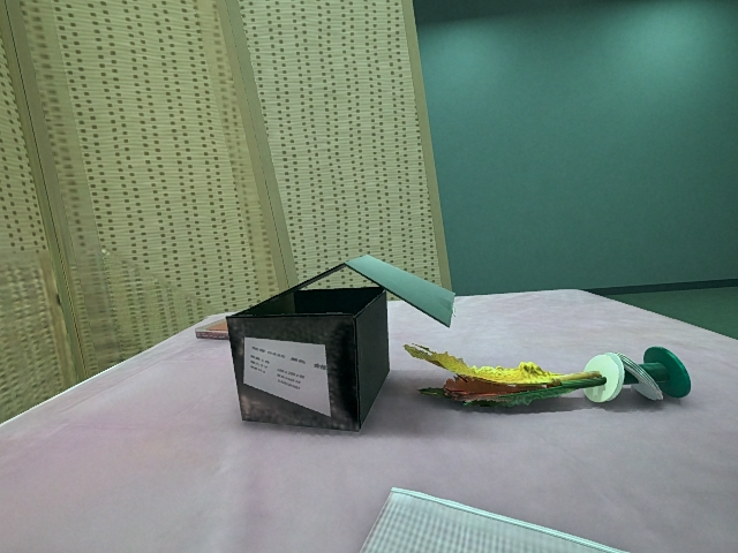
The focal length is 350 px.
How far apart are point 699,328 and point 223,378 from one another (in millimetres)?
533

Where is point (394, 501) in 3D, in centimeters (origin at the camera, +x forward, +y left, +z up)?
(17.7, -1.3, -11.3)

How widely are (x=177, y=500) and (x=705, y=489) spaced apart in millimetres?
281

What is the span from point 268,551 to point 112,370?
0.370m

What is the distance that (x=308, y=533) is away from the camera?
17.2 centimetres

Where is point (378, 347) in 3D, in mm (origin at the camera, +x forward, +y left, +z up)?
(315, -8, -64)

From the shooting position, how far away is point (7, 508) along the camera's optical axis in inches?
7.97

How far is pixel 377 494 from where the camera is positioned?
194mm

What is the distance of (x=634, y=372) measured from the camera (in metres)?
0.258

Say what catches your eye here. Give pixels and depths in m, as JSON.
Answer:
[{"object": "feather shuttlecock", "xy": [617, 368], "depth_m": 0.259}, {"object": "black box", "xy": [317, 361], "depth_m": 0.251}]

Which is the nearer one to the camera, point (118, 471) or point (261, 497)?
point (261, 497)

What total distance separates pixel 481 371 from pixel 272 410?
172 millimetres

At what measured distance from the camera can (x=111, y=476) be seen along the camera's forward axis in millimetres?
225

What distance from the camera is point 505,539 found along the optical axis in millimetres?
150

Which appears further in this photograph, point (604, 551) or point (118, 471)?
point (118, 471)

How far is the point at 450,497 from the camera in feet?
0.620

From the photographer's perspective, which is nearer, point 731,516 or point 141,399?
point 731,516

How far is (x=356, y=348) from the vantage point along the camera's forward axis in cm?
25.0
